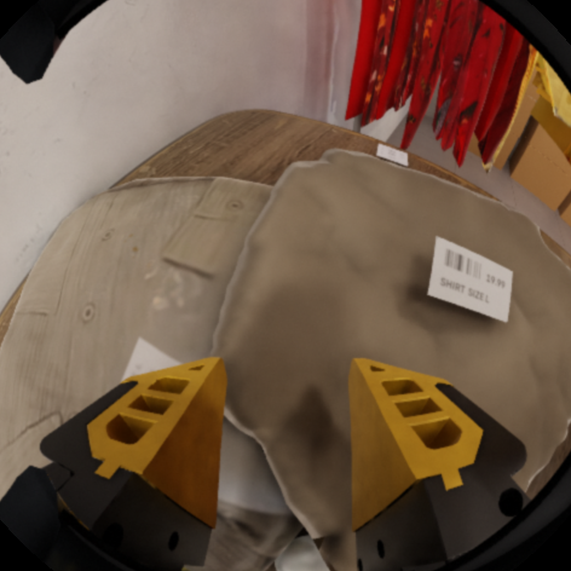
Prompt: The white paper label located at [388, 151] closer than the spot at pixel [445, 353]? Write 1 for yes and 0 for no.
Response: 0

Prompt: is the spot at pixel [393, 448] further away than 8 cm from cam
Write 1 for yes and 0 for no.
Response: 0

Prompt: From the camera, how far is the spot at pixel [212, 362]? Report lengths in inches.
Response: About 3.3 in

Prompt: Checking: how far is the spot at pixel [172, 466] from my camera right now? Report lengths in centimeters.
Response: About 4.2 cm

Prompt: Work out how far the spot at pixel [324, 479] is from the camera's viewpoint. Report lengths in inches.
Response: About 3.6 in

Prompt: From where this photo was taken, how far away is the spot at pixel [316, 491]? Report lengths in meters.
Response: About 0.087 m

